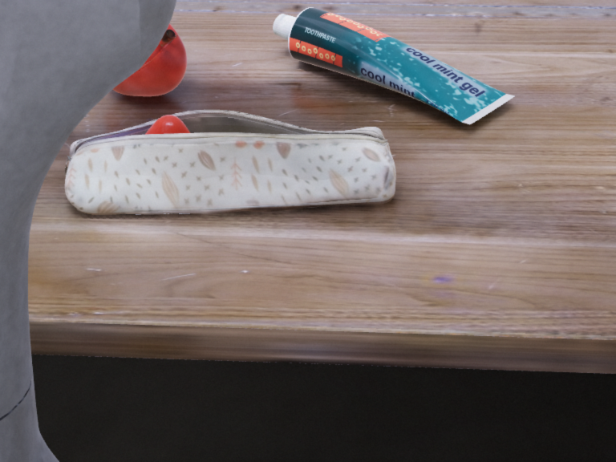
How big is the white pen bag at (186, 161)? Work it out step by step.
Physical span ≈ 20.8 cm
Endpoints: (65, 163), (393, 160)
Span in the image = √((393 - 65)² + (163 - 160)²) = 328 px
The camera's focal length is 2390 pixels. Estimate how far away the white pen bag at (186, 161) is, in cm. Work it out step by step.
Depth = focal length · physical span / span in the image = 2390 · 20.8 / 328 = 151.6 cm
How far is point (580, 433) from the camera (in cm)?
285.0
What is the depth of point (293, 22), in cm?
168.8
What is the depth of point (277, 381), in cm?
295.8
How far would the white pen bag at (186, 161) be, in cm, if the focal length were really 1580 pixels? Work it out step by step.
Depth = focal length · physical span / span in the image = 1580 · 20.8 / 328 = 100.2 cm
